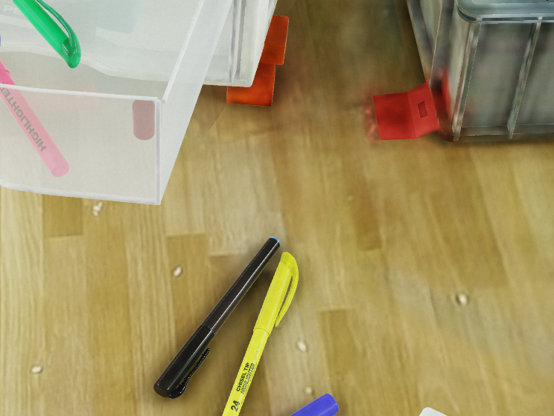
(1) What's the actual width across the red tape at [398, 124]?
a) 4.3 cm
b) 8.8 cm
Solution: a
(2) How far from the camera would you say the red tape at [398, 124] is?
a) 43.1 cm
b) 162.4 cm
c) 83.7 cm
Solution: c
